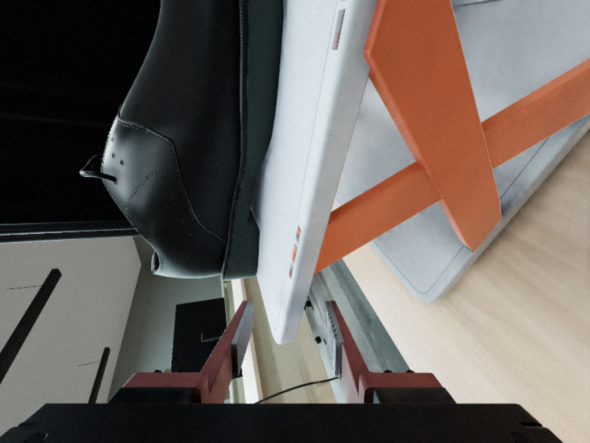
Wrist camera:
Input: Nearer to camera: pixel (x=222, y=304), or the black shoe at (x=218, y=74)? Format: JSON
Output: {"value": "black shoe at (x=218, y=74)"}
Input: What's the length of the vector from pixel (x=0, y=78) to the black shoe at (x=218, y=74) (meters)? No need to be exact. Format: JSON
Output: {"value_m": 1.72}
Input: Please report the distance between the lens and pixel (x=573, y=208). (Unit: meters) No need to be exact. Format: JSON
Output: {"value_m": 0.14}
Input: Checking: how far is pixel (x=253, y=4) from my camera right now (meters)? No need to be exact. Format: JSON
Output: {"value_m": 0.11}
Input: Assess if pixel (x=381, y=245) is at a larger distance from the camera than pixel (x=0, y=78). Format: JSON
Output: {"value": false}
Input: Find the distance between pixel (x=519, y=361) and the camera. (Unit: meters) No need to be exact. Format: JSON
Output: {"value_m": 0.17}
